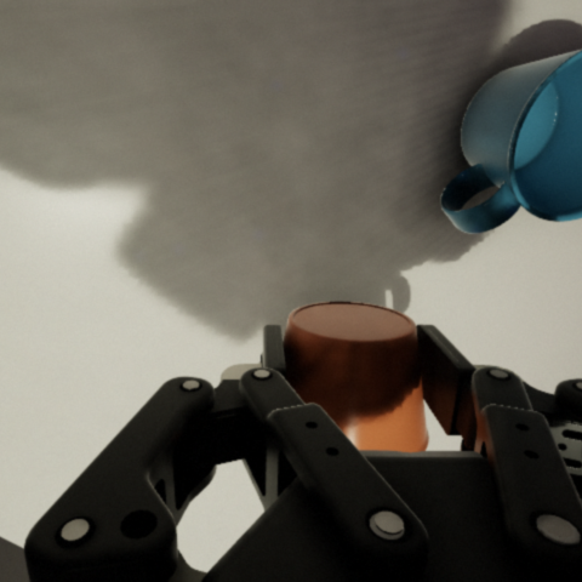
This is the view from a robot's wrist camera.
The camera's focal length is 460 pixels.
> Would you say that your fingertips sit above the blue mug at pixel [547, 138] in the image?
Nope
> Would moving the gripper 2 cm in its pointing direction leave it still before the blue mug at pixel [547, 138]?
Yep
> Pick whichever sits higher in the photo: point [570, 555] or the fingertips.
The fingertips
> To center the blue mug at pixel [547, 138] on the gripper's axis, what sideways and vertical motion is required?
Right: 9.0 cm; up: 7.2 cm
